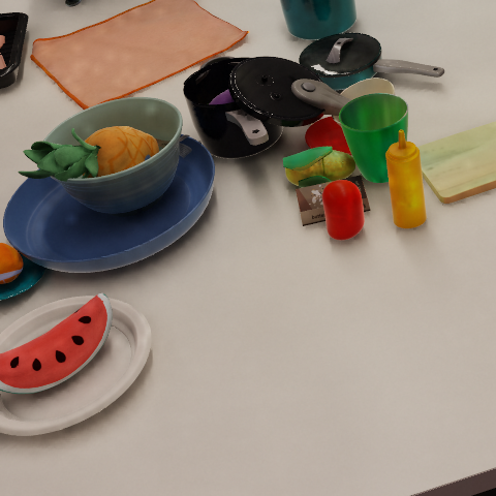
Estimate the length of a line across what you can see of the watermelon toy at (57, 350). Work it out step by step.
True size: about 4.9 cm
Edge pixels: (46, 331), (73, 375)
Size in the image = sqrt((73 - 46)^2 + (375 - 331)^2) = 52 px
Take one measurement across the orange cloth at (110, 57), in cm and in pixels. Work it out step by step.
True size: about 28.1 cm
Edge pixels: (50, 78), (223, 20)
Size in the image = sqrt((223 - 50)^2 + (78 - 20)^2) = 182 px
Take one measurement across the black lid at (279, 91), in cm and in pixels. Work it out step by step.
True size: about 12.2 cm
Edge pixels: (233, 69), (324, 114)
Size in the image = sqrt((324 - 233)^2 + (114 - 69)^2) = 102 px
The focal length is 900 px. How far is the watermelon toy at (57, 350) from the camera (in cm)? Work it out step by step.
Depth = focal length * true size / size in the image = 900 * 4.9 / 52 = 84.8 cm
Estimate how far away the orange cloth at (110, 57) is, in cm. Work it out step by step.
Depth = focal length * true size / size in the image = 900 * 28.1 / 182 = 139.0 cm
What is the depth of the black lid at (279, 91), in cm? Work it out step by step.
Depth = focal length * true size / size in the image = 900 * 12.2 / 102 = 107.6 cm
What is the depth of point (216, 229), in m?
1.014
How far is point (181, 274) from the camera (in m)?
0.964
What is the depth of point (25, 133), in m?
1.258
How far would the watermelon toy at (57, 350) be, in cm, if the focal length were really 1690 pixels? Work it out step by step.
Depth = focal length * true size / size in the image = 1690 * 4.9 / 52 = 159.2 cm
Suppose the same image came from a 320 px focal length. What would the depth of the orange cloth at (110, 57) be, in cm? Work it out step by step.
Depth = focal length * true size / size in the image = 320 * 28.1 / 182 = 49.4 cm
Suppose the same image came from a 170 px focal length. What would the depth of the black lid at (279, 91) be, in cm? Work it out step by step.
Depth = focal length * true size / size in the image = 170 * 12.2 / 102 = 20.3 cm
